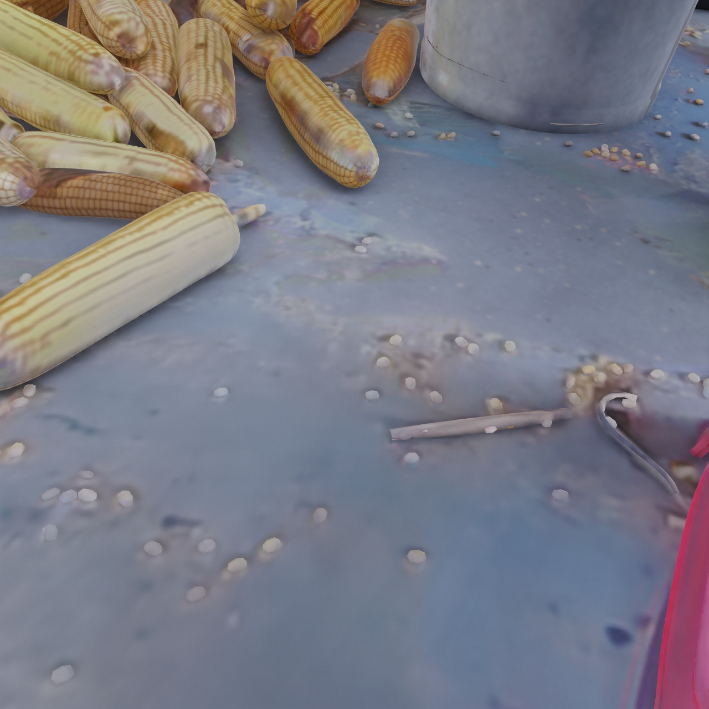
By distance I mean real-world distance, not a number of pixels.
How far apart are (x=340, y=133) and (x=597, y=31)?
0.844 ft

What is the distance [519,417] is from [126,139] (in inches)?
15.58

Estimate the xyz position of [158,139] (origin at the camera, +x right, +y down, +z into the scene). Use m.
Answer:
(-0.158, -0.174, 0.579)

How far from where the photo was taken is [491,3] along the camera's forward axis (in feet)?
2.126

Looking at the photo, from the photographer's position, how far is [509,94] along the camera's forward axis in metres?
0.695

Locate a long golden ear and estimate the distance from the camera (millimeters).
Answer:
(345, 153), 581 millimeters

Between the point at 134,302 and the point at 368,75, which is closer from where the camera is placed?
the point at 134,302

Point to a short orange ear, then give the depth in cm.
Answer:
[397,58], 71.3 cm

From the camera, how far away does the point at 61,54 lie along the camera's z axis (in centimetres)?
58.5

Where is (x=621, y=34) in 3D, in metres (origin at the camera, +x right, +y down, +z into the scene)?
(0.240, -0.288, 0.644)

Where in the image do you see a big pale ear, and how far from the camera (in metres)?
[46,308], 0.416 metres

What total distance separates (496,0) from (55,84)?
1.275 ft

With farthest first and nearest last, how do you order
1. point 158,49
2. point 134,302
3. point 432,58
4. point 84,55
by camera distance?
point 432,58 > point 158,49 > point 84,55 > point 134,302

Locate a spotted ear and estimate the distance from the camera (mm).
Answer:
(204,78), 634 mm

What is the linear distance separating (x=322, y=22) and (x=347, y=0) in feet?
0.252

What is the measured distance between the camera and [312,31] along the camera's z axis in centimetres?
77.0

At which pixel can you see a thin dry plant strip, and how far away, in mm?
(443, 430), 430 mm

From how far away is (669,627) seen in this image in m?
0.295

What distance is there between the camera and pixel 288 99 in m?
0.642

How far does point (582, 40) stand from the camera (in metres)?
0.644

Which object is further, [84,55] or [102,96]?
[102,96]

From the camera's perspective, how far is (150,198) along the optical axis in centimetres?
52.7
